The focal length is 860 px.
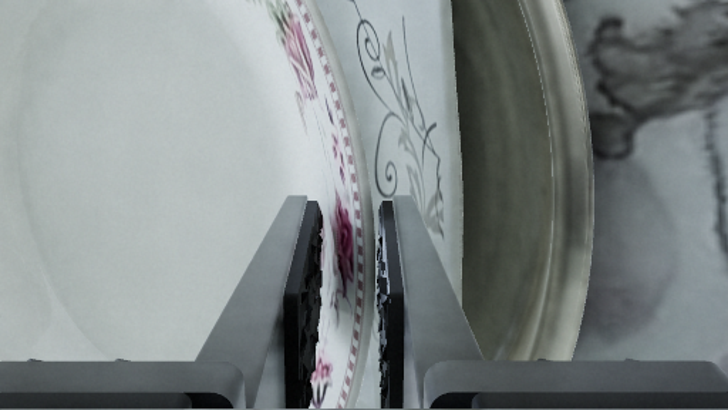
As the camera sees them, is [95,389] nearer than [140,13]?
Yes

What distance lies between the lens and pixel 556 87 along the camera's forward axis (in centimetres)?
16.4

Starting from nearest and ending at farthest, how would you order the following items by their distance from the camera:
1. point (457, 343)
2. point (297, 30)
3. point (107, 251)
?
point (457, 343) → point (297, 30) → point (107, 251)

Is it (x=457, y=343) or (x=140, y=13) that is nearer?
(x=457, y=343)

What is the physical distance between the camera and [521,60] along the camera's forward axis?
198 mm

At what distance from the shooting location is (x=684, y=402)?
7.0 cm

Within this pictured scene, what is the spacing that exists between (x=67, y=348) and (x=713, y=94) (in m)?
0.183

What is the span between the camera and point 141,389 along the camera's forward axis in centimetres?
7.2

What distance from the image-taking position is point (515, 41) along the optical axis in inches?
7.79

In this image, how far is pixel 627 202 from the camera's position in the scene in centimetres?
19.5

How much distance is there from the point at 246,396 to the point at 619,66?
0.135 meters

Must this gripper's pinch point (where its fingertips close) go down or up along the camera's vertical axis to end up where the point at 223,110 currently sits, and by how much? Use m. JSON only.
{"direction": "up", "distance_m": 0.032}

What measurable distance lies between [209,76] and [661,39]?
0.330ft

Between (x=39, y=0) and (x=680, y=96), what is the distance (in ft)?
0.531

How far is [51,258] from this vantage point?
25.0cm

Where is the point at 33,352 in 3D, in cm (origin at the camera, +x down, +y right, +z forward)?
(4.3, -9.6, 25.0)

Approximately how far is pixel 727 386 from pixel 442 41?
121 mm

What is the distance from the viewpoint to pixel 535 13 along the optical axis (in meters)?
0.163

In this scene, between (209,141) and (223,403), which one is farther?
(209,141)

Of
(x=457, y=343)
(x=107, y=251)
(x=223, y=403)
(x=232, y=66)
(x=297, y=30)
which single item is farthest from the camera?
(x=107, y=251)

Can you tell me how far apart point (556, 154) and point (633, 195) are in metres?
0.037

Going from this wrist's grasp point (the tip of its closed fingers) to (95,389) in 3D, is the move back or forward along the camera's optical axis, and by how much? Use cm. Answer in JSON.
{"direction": "back", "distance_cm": 9.5}

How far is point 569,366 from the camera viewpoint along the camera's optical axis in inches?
2.99

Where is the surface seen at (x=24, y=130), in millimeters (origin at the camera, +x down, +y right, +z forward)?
(-21, -97, 246)

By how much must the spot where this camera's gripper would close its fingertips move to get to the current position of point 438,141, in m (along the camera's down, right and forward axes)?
(-0.024, 0.019, 0.024)

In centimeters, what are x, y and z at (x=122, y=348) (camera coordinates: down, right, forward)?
(3.9, -6.6, 23.8)

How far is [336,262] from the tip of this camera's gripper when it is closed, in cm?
0.4
